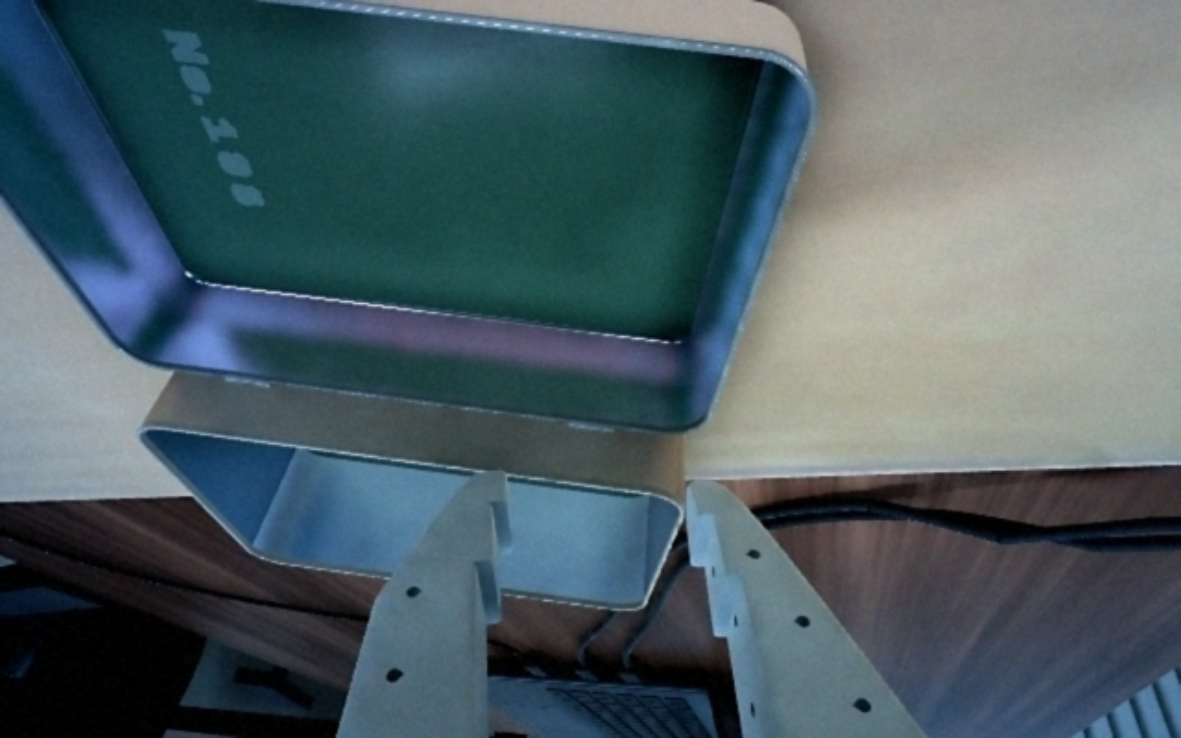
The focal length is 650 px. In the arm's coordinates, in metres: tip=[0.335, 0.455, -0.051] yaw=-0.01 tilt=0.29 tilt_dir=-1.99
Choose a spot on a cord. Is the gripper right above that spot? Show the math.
Cord: pixel (1161, 541)
Spot straight below the gripper: (610, 270)
Error right in the picture ≈ 0.161 m
Error up in the picture ≈ -0.089 m
Picture right, in the arm's axes = (cos(yaw), sin(yaw)) = (cos(-0.01), sin(-0.01)) = (1.000, -0.010)
Picture up, in the arm's axes = (-sin(yaw), cos(yaw)) = (0.010, 1.000)
Move = error right × picture right + error up × picture up = 0.161 × (1.000, -0.010) + (-0.089) × (0.010, 1.000) = (0.160, -0.091) m
New position = tip + move = (0.335, 0.455) + (0.160, -0.091) = (0.495, 0.364) m
Length of the move = √(0.160² + (-0.091)²) = 0.184 m
Lined up (within 0.02 m)? 0.184 ≥ 0.02, so no
